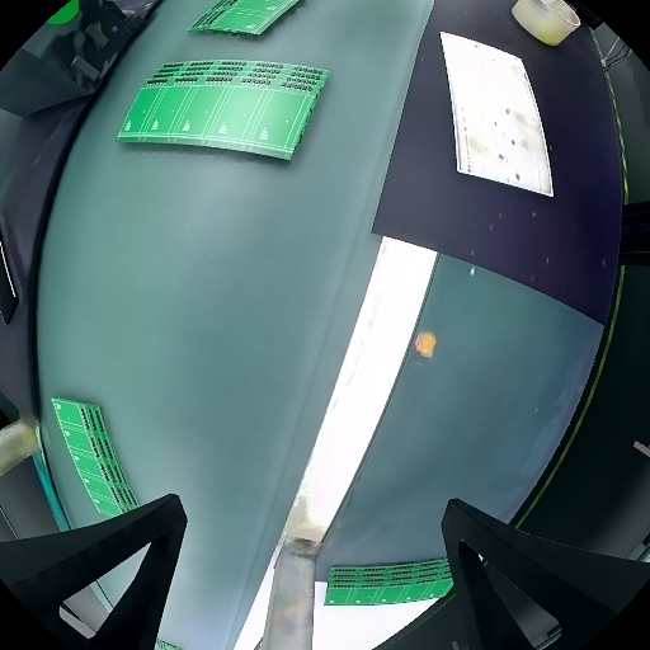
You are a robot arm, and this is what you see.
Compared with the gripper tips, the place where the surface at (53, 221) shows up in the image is higher.
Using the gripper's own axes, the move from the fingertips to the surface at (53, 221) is 32.2 centimeters to the left, 16.1 centimeters up and 16.8 centimeters forward.
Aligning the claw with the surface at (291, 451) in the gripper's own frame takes 2.8 centimeters to the left and 8.6 centimeters down.
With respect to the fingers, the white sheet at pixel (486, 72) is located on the right.
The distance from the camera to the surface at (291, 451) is 25.0 centimeters.
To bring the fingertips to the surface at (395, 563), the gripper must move 9.7 centimeters to the right, 28.1 centimeters down and 15.3 centimeters forward.
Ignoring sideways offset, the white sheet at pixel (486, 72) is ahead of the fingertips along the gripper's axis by 15.3 centimeters.
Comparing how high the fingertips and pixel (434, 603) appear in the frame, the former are higher.
